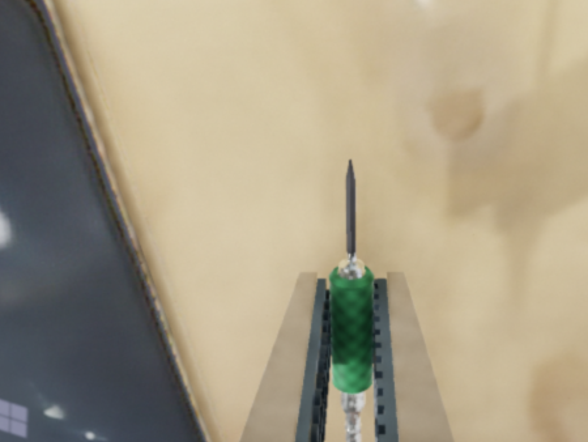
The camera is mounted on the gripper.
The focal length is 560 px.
Q: So is the green screwdriver seen at [358, 360] further from the camera than 0.17 m, would you say? Return a boolean.
A: False
Q: the depth at pixel [337, 28], in m?
A: 0.129
Q: the depth at pixel [88, 107], in m?
A: 0.149
Q: I want to know how far pixel [495, 394] is from the camera. Measure in m.
A: 0.162
Q: Camera distance of pixel [554, 5], in m?
A: 0.116
Q: is pixel [131, 204] further away than 0.1 m from cam
Return a boolean.
A: True
